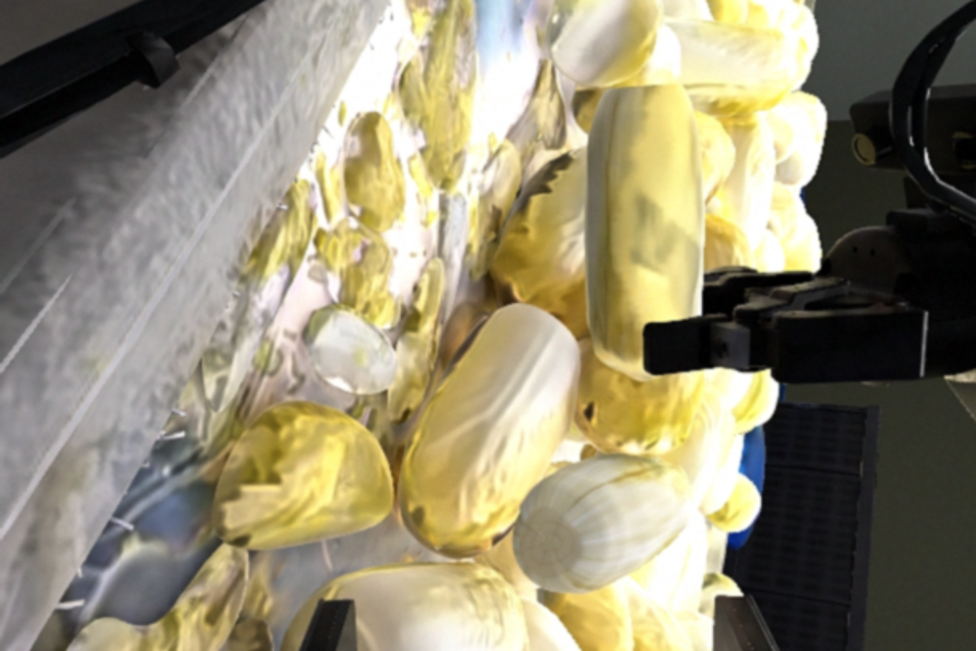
### Tell me how much farther the gripper must advance to line up with the pale yellow rounded cylinder near [646, 154]. In centimetres, please.
It's 18.1 centimeters.

### Tell me how much farther the gripper must advance to line up with the point at [609, 392]. In centimetres, please.
It's 28.6 centimeters.

### Tell me how much farther the gripper must advance to line up with the point at [218, 537]. In centimetres, please.
It's 12.8 centimeters.

### Tell me how much farther the gripper must advance to line up with the point at [479, 92]. In centimetres, please.
It's 34.2 centimeters.

### wrist view, fingers at the pale yellow rounded cylinder near [646, 154], up or down?
It's up.

